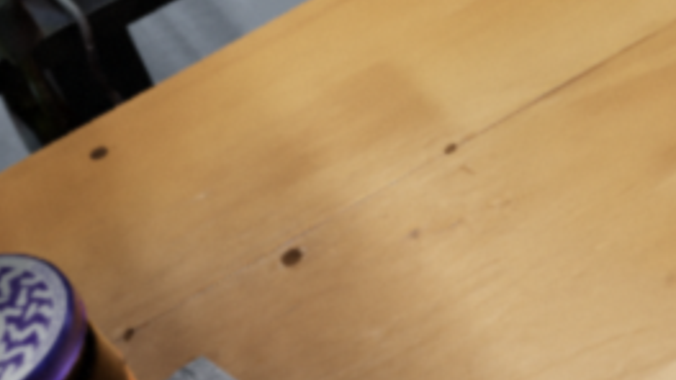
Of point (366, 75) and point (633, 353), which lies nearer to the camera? Point (633, 353)
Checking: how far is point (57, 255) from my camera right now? 742 millimetres
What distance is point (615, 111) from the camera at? 704 millimetres
